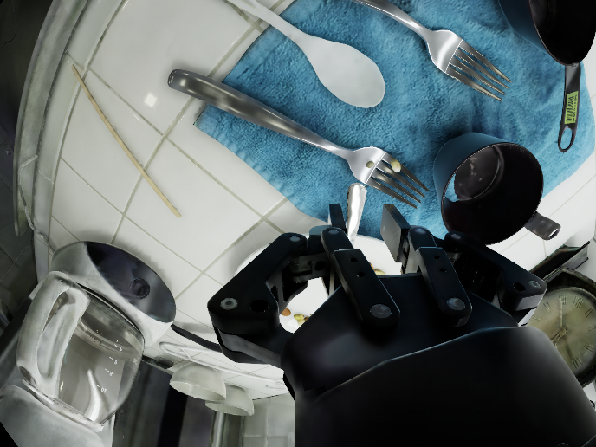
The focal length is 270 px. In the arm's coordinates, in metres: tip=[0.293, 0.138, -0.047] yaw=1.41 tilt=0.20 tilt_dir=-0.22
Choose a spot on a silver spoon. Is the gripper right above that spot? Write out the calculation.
Silver spoon: at (356, 193)
Going straight down, the gripper lands at: (357, 202)
Error right in the image ≈ -0.001 m
Error up in the image ≈ 0.008 m
Image right, in the arm's axes = (cos(yaw), sin(yaw)) = (cos(1.41), sin(1.41)) = (0.160, 0.987)
Image up, in the arm's axes = (-sin(yaw), cos(yaw)) = (-0.987, 0.160)
Move = error right · image right + error up · image up = -0.001 · (0.160, 0.987) + 0.008 · (-0.987, 0.160) = (-0.008, 0.000) m
New position = tip + move = (0.293, 0.138) + (-0.008, 0.000) = (0.285, 0.138) m
Length of the move = √((-0.008)² + 0.000²) = 0.008 m
Lined up (within 0.02 m)? 0.008 < 0.02, so yes
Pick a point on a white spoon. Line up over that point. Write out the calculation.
White spoon: at (342, 72)
Going straight down, the gripper lands at: (357, 202)
Error right in the image ≈ -0.013 m
Error up in the image ≈ 0.086 m
Image right, in the arm's axes = (cos(yaw), sin(yaw)) = (cos(1.41), sin(1.41)) = (0.160, 0.987)
Image up, in the arm's axes = (-sin(yaw), cos(yaw)) = (-0.987, 0.160)
Move = error right · image right + error up · image up = -0.013 · (0.160, 0.987) + 0.086 · (-0.987, 0.160) = (-0.087, 0.001) m
New position = tip + move = (0.293, 0.138) + (-0.087, 0.001) = (0.206, 0.139) m
Length of the move = √((-0.087)² + 0.001²) = 0.087 m
Already lined up (within 0.02 m)? 0.087 ≥ 0.02, so no
